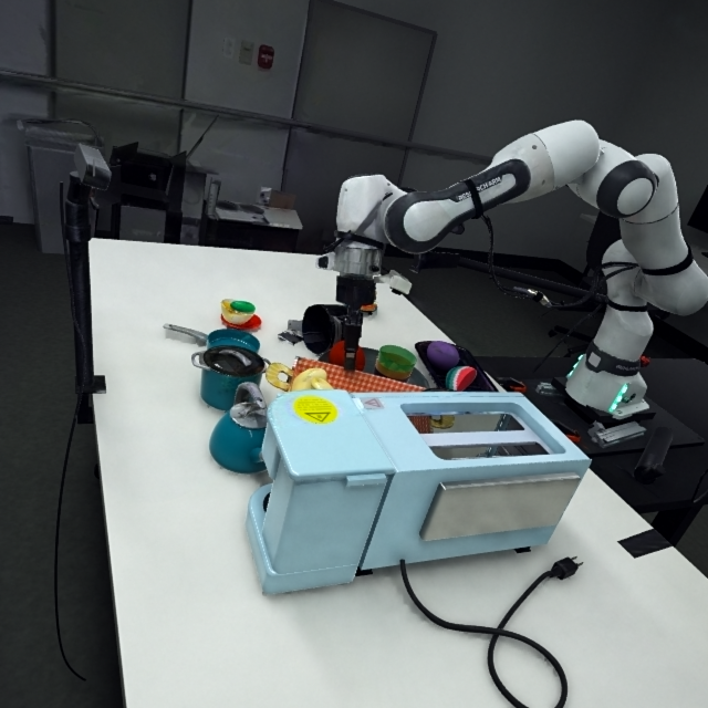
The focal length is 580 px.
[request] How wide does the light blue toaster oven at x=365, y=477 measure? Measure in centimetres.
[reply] 24.1
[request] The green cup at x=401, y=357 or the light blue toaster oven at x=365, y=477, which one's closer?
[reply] light blue toaster oven
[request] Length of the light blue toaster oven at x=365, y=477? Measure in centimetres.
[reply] 48.0
